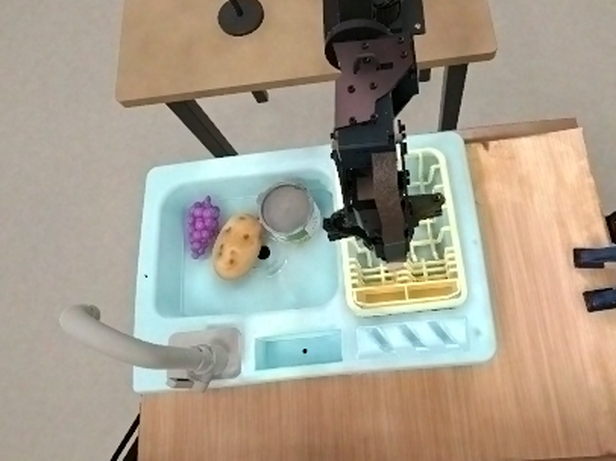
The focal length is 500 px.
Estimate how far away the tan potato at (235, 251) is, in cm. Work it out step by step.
Real span ≈ 8.3 cm
Endpoints: (223, 280), (251, 215)
Span in pixels = sqrt((251 - 223)^2 + (280 - 215)^2) = 71 px
Depth = focal length * real span / span in pixels = 500 * 8.3 / 71 = 58.5 cm
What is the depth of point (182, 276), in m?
0.62
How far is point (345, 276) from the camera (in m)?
0.54
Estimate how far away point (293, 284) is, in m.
0.61
